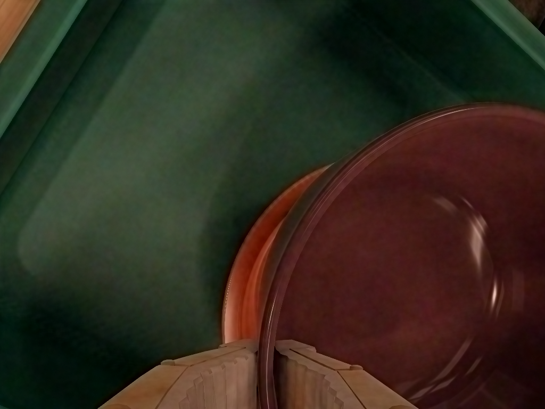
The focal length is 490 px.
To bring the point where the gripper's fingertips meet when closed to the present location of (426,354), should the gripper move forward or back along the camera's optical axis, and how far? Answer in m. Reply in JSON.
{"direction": "forward", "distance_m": 0.058}

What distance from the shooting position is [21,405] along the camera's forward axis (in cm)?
19.3

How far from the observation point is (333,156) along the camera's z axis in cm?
28.8

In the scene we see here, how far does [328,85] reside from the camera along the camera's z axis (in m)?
0.281

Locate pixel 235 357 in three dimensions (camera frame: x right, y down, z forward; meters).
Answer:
(-0.009, 0.039, 0.123)

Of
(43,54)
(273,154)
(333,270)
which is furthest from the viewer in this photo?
(273,154)

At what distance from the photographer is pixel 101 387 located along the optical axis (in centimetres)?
24.0

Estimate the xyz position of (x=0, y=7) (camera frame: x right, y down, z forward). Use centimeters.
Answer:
(-12.9, -9.4, 23.1)

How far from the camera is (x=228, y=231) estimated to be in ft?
0.902

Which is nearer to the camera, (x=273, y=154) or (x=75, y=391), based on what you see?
(x=75, y=391)

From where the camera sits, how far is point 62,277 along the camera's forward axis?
0.252 meters

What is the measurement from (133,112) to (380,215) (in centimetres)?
13.8

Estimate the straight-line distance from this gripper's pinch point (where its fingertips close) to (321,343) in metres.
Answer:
0.047

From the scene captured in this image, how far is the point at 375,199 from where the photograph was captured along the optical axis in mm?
193

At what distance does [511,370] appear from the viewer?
0.674 ft

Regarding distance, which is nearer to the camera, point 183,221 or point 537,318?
point 537,318

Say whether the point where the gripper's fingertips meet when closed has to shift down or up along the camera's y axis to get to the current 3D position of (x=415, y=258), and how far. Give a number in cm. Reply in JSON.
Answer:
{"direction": "up", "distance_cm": 2.2}

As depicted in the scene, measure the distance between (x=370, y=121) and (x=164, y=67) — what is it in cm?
12.3

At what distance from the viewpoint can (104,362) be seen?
261mm

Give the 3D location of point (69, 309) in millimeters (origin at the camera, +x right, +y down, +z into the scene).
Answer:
(-107, 55, 255)

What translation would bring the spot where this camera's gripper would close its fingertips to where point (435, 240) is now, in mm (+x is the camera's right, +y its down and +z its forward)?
(70, -29, 53)

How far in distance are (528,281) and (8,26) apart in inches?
10.39

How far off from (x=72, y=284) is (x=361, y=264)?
152mm

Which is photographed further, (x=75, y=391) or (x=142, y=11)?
(x=142, y=11)

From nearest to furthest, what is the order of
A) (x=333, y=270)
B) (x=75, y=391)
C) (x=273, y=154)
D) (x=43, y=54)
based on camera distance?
(x=43, y=54) < (x=333, y=270) < (x=75, y=391) < (x=273, y=154)

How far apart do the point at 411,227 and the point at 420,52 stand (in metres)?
0.133

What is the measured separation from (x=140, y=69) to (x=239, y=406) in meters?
0.183
